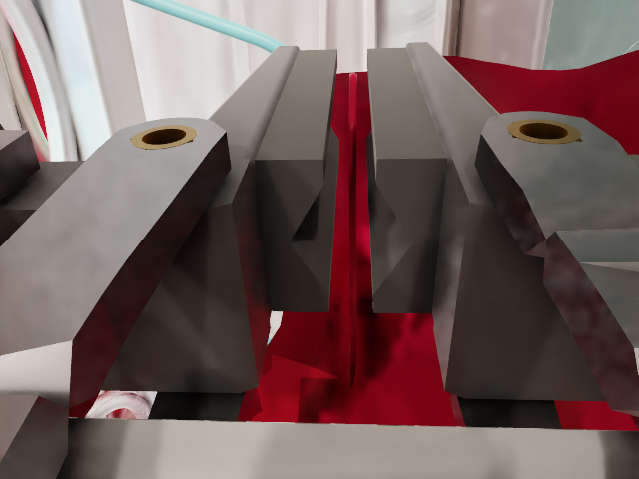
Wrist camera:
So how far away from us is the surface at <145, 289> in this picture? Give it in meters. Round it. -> Roughly 0.03 m.
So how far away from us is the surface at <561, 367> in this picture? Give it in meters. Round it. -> Roughly 0.05 m.
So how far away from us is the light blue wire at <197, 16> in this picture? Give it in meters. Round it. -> Roughly 0.11 m.
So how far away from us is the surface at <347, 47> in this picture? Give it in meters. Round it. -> Roughly 0.36 m.
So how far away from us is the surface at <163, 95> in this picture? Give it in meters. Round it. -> Roughly 0.44 m.
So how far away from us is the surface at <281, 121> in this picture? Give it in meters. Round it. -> Roughly 0.07 m.
